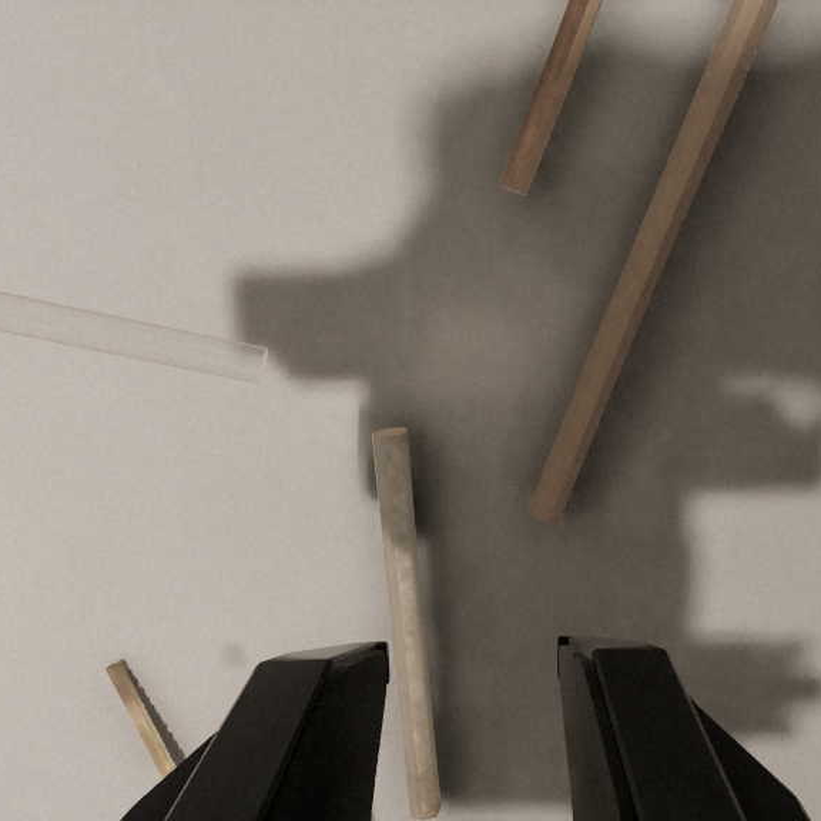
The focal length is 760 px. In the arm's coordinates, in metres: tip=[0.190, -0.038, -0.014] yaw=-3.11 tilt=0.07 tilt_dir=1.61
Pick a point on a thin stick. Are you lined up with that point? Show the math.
Thin stick: at (424, 796)
Spot straight below the gripper: (472, 524)
Error right in the image ≈ -0.010 m
Error up in the image ≈ -0.056 m
Image right, in the arm's axes = (cos(yaw), sin(yaw)) = (cos(-3.11), sin(-3.11)) = (-1.000, -0.032)
Image up, in the arm's axes = (-sin(yaw), cos(yaw)) = (0.032, -1.000)
Move = error right * image right + error up * image up = -0.010 * (-1.000, -0.032) + (-0.056) * (0.032, -1.000) = (0.008, 0.056) m
New position = tip + move = (0.190, -0.038) + (0.008, 0.056) = (0.198, 0.018) m
Length of the move = sqrt(0.008^2 + 0.056^2) = 0.057 m
Lined up (within 0.02 m)? 0.057 >= 0.02, so no
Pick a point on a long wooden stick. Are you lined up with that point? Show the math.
Long wooden stick: at (137, 716)
Spot straight below the gripper: (472, 524)
Error right in the image ≈ -0.066 m
Error up in the image ≈ -0.039 m
Image right, in the arm's axes = (cos(yaw), sin(yaw)) = (cos(-3.11), sin(-3.11)) = (-1.000, -0.032)
Image up, in the arm's axes = (-sin(yaw), cos(yaw)) = (0.032, -1.000)
Move = error right * image right + error up * image up = -0.066 * (-1.000, -0.032) + (-0.039) * (0.032, -1.000) = (0.065, 0.041) m
New position = tip + move = (0.190, -0.038) + (0.065, 0.041) = (0.255, 0.003) m
Length of the move = sqrt(0.065^2 + 0.041^2) = 0.077 m
Lined up (within 0.02 m)? 0.077 >= 0.02, so no
